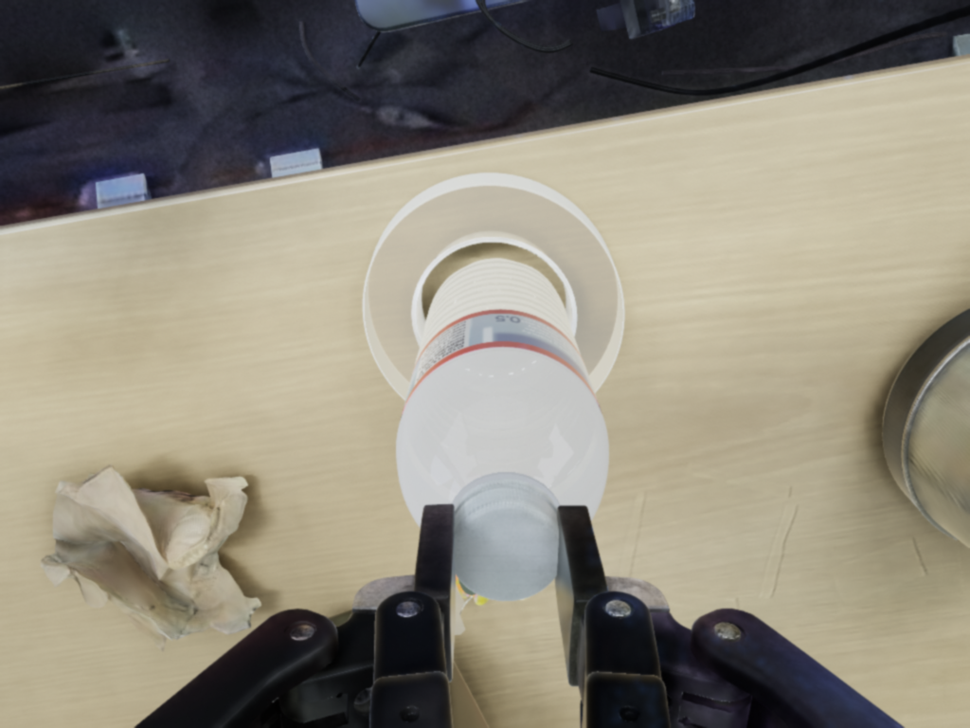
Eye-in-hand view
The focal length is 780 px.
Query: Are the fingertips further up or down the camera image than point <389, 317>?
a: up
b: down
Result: b: down
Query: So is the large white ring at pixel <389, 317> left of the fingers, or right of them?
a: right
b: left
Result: b: left
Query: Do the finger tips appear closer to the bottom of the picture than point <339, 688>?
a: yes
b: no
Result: b: no
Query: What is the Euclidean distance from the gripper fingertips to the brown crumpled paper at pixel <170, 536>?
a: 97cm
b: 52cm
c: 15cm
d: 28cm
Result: d: 28cm
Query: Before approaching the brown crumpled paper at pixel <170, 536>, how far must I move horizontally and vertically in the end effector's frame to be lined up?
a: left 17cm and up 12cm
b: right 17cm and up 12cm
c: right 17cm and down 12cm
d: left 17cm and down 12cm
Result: d: left 17cm and down 12cm
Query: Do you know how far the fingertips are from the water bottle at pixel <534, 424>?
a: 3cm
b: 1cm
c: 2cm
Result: a: 3cm
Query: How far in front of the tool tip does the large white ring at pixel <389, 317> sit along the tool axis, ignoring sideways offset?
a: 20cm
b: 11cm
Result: a: 20cm
